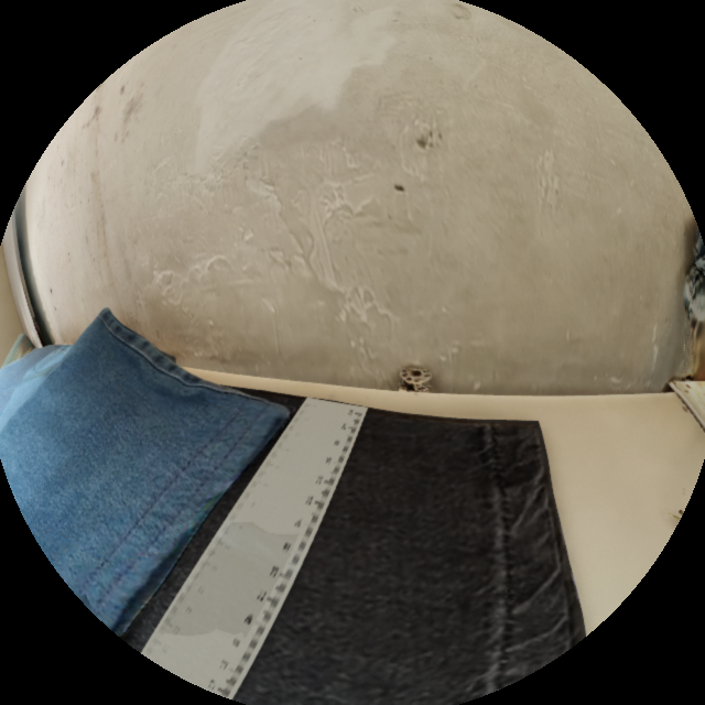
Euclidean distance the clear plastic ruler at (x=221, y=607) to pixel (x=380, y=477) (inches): 3.0
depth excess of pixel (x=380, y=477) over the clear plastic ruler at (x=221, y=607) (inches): 1.9
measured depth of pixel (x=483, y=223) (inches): 4.2
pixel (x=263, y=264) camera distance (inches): 5.7
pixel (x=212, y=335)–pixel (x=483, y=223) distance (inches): 8.0
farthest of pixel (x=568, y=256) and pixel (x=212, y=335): pixel (x=212, y=335)
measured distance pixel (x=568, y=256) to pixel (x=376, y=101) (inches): 5.3
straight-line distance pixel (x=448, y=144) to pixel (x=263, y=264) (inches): 5.0
